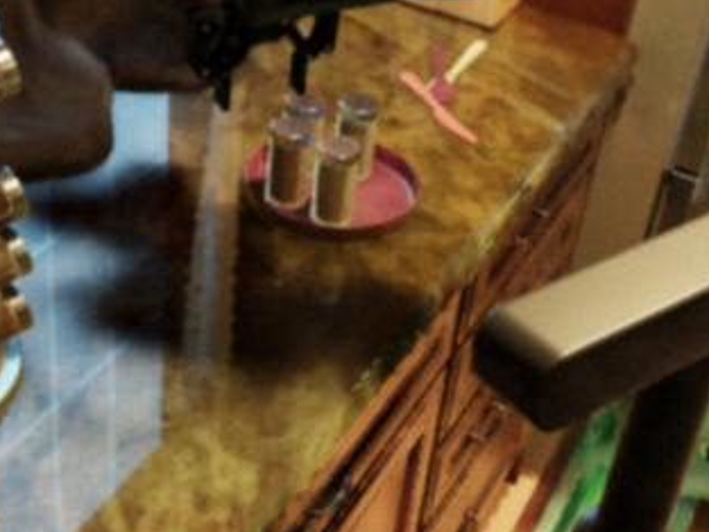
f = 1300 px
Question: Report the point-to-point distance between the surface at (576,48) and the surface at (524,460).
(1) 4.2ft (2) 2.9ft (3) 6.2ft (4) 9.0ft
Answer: 2

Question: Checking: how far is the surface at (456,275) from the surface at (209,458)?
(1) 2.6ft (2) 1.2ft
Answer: 2

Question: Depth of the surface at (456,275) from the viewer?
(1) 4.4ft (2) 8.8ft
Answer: 1

